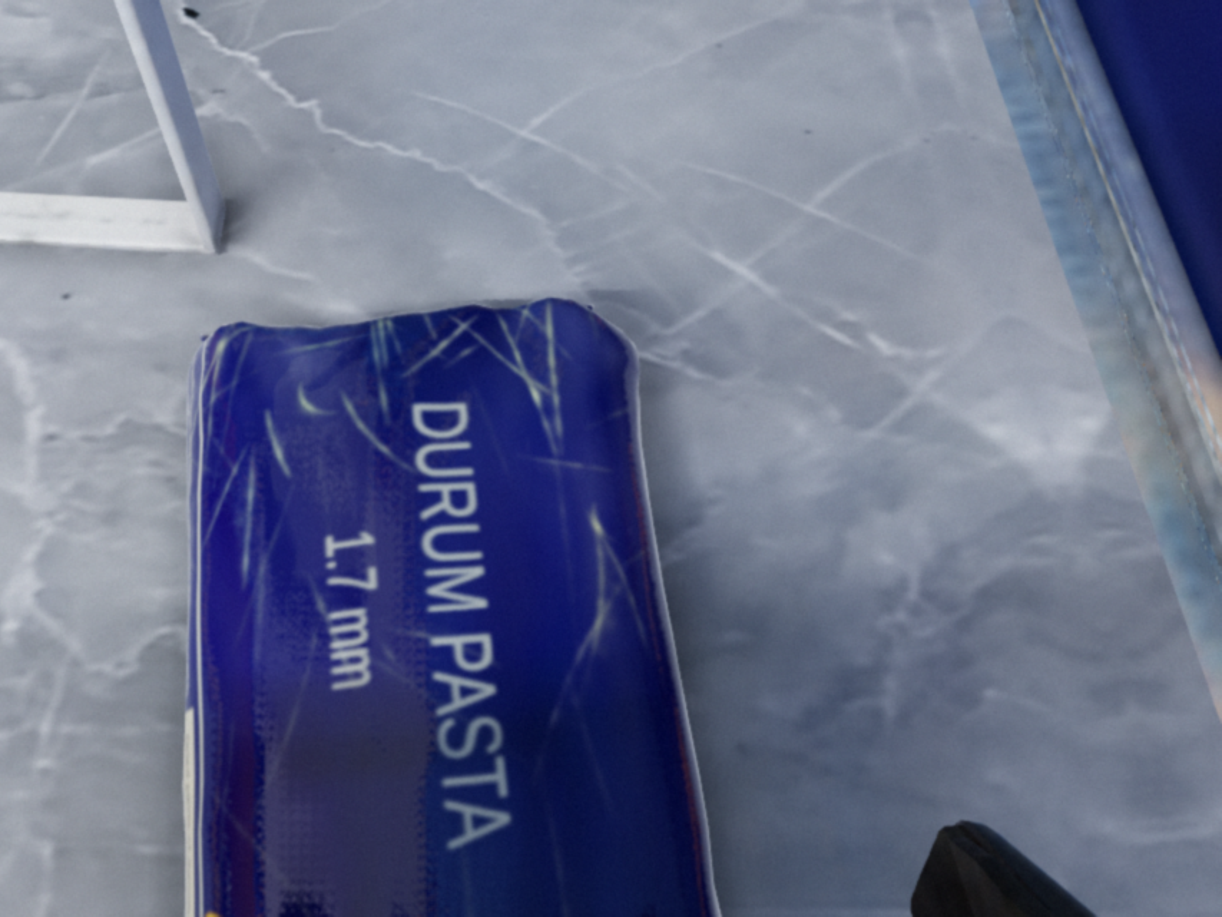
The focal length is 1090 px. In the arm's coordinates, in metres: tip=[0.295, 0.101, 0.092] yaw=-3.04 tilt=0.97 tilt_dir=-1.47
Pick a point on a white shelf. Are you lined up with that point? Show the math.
White shelf: pixel (82, 224)
Going straight down, the gripper lands at: (456, 895)
Error right in the picture ≈ -0.071 m
Error up in the picture ≈ 0.126 m
Picture right, in the arm's axes = (cos(yaw), sin(yaw)) = (cos(-3.04), sin(-3.04)) = (-0.995, -0.101)
Picture up, in the arm's axes = (-sin(yaw), cos(yaw)) = (0.101, -0.995)
Move = error right × picture right + error up × picture up = -0.071 × (-0.995, -0.101) + 0.126 × (0.101, -0.995) = (0.083, -0.118) m
New position = tip + move = (0.295, 0.101) + (0.083, -0.118) = (0.378, -0.017) m
Distance to move = √(0.083² + (-0.118)²) = 0.144 m
Lined up (within 0.02 m)? 0.144 ≥ 0.02, so no
